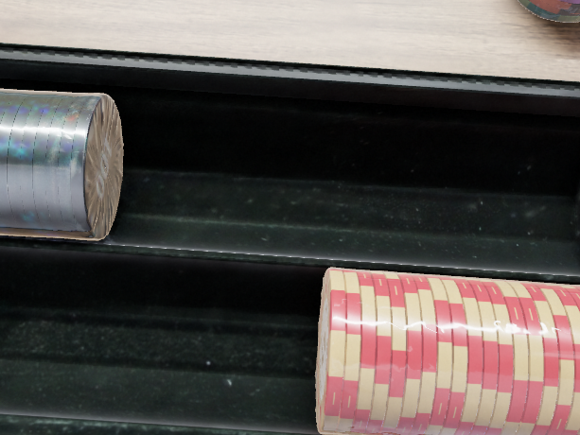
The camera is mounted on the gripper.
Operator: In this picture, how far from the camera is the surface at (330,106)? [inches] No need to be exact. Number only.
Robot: 7
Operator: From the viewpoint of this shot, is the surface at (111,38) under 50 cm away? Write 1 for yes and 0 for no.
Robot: 1
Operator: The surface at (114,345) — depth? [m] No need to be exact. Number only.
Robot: 0.18
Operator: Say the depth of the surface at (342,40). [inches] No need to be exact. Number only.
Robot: 9
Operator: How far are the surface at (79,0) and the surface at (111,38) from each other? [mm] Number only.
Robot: 18
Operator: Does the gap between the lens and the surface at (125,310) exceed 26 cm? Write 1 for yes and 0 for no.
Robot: 0
